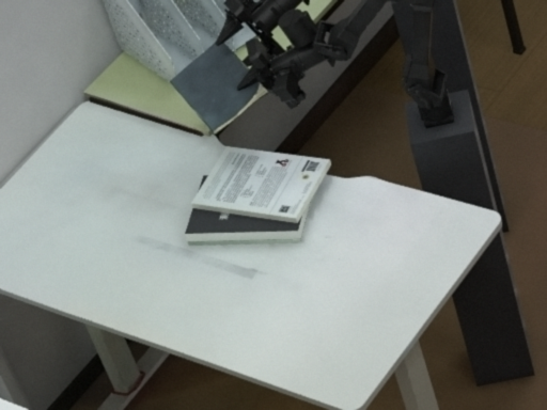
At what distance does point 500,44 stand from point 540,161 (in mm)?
519

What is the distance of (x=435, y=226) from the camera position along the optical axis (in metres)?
4.381

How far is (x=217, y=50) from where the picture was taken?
15.007 feet

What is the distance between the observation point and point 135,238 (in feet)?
15.056

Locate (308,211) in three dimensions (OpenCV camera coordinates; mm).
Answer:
(75, 15, 4506)

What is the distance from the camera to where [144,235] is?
4.589 metres

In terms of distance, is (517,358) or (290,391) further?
(517,358)

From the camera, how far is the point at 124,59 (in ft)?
16.543

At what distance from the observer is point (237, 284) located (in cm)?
440.3

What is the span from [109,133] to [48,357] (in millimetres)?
635

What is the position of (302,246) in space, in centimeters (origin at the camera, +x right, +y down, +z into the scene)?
(6.2, 8.7, 443.9)

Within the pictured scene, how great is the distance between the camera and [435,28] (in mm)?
4882

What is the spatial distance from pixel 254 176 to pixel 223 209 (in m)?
0.108

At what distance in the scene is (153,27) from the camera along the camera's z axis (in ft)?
16.589

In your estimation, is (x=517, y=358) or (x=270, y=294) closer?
(x=270, y=294)

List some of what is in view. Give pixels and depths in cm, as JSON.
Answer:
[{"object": "dark blue-grey book", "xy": [204, 79], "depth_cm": 454.4}, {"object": "white book", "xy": [282, 195], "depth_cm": 449.0}, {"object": "black book", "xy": [203, 231], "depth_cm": 448.9}]

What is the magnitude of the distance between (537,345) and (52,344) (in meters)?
1.187
